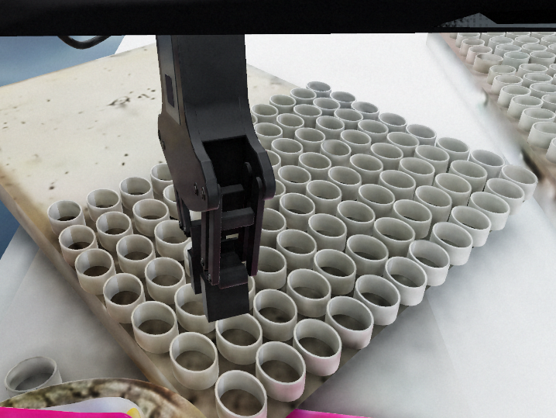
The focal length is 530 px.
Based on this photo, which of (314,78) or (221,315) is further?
(314,78)

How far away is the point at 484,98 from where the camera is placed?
2.237 ft

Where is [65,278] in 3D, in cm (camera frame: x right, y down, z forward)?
(-18.4, 6.0, 44.6)

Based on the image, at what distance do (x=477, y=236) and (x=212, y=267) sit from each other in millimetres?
311

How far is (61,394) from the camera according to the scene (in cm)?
30.6

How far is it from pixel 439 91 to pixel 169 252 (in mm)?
517

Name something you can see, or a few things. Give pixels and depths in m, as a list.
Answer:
- rings [305,145]: 0.545 m
- ring [38,363]: 0.365 m

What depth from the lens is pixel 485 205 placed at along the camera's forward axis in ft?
1.592

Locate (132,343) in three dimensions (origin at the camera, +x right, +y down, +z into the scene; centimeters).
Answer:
(-10.2, 9.4, 36.4)

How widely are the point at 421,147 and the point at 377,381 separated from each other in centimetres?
25.6

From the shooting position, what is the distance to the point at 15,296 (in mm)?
428

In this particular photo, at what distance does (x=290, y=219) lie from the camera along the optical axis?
1.484ft

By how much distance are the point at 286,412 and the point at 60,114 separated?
45.7cm

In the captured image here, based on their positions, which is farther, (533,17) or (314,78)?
(314,78)

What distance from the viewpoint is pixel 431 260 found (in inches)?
16.99

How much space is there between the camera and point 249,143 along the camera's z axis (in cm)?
17.9

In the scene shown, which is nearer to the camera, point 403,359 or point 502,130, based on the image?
point 403,359

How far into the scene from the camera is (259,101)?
0.649m
